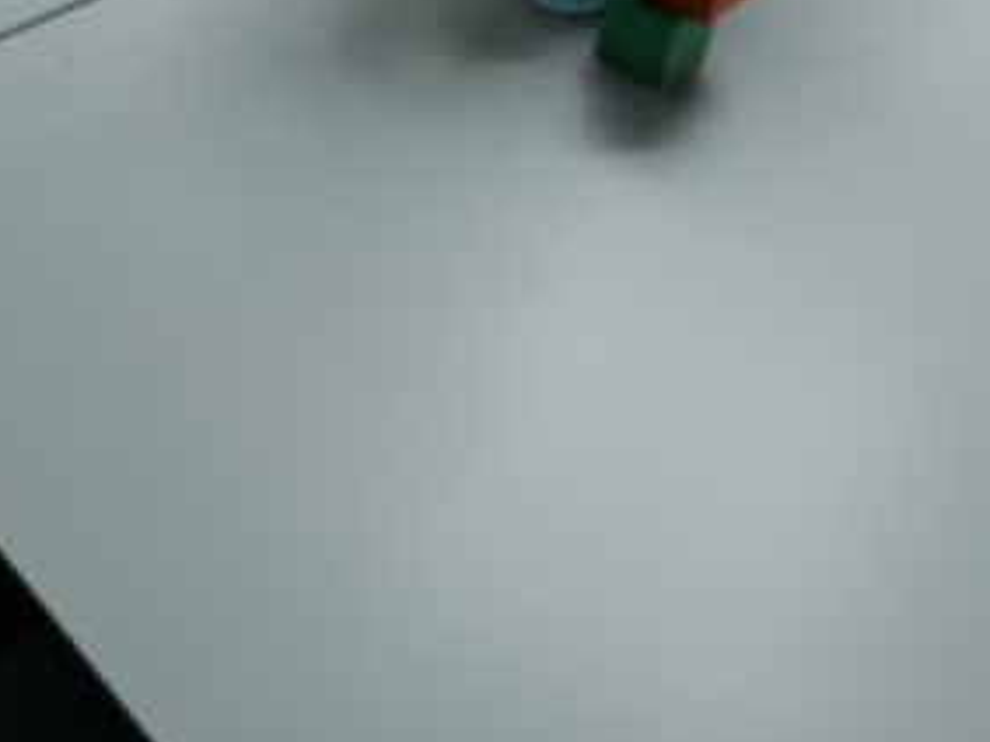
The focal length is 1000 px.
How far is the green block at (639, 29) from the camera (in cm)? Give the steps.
True span ≈ 7.2 cm
Endpoints: (602, 7), (699, 65)
Span in the image = sqrt((699 - 602)^2 + (65 - 7)^2) = 113 px
Distance = focal length * true span / span in the image = 1000 * 7.2 / 113 = 63.7 cm
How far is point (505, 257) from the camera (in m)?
0.503
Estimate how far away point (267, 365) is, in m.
0.452
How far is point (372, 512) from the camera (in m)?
0.398
